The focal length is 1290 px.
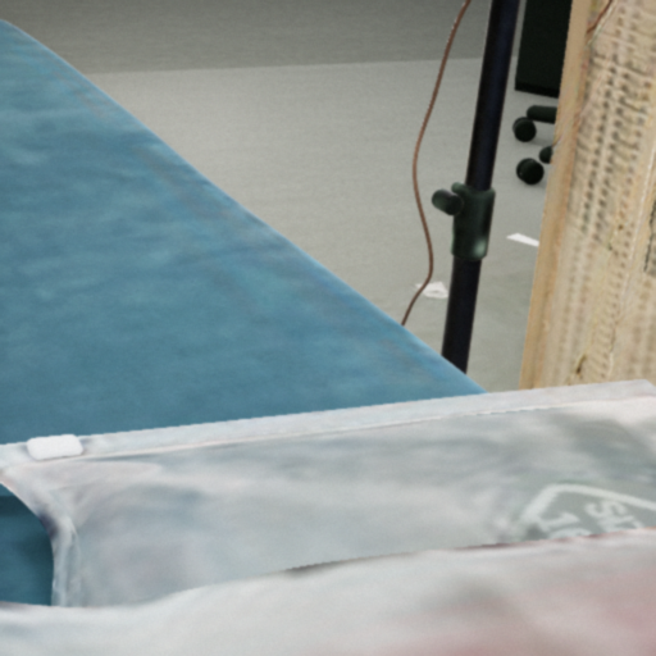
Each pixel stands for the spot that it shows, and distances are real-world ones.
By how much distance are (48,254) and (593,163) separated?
37.04 inches

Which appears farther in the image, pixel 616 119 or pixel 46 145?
pixel 616 119

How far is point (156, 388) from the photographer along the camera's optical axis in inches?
14.85

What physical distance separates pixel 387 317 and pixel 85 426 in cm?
12.5

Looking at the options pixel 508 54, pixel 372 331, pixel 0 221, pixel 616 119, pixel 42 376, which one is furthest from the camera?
pixel 616 119

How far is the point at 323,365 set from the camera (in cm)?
40.0

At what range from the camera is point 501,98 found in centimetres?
92.5

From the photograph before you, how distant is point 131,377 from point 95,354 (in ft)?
0.061

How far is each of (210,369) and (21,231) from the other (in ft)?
0.427

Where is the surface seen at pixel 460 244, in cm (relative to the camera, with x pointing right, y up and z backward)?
(9.9, 6.3, -96.9)

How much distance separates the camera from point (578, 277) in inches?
53.48

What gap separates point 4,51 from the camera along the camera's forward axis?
73.1 centimetres

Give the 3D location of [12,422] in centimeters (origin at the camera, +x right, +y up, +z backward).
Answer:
(-8.6, -2.6, -35.3)

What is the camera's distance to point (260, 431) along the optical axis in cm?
32.8

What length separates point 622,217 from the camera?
1.277m

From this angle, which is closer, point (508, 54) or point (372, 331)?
point (372, 331)

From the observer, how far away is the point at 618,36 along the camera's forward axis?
1261mm
